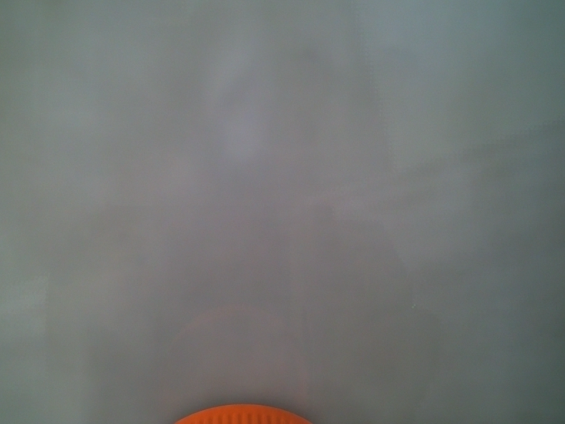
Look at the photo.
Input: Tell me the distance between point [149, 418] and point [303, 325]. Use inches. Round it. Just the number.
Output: 1
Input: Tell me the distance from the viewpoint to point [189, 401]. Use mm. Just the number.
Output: 103
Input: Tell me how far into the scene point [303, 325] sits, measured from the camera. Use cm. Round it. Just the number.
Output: 10
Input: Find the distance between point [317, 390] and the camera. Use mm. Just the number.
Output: 104
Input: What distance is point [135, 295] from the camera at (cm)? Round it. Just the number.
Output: 10
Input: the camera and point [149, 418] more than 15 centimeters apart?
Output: No
